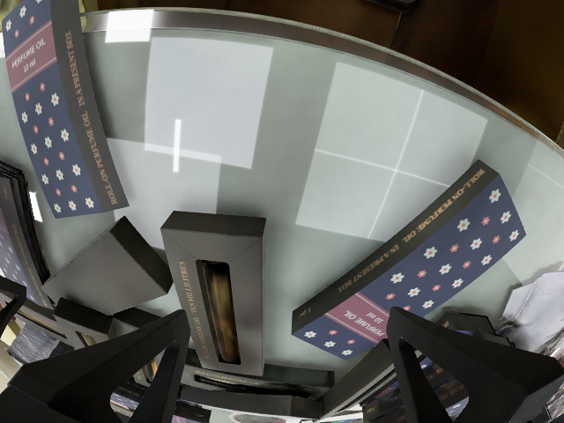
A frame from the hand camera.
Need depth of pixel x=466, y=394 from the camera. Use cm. Roughly 14.6 cm
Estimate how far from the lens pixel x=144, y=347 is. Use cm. Roughly 7.1 cm
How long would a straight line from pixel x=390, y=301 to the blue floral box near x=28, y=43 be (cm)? Roughly 29.0 cm
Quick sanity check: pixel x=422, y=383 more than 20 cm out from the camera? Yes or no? No
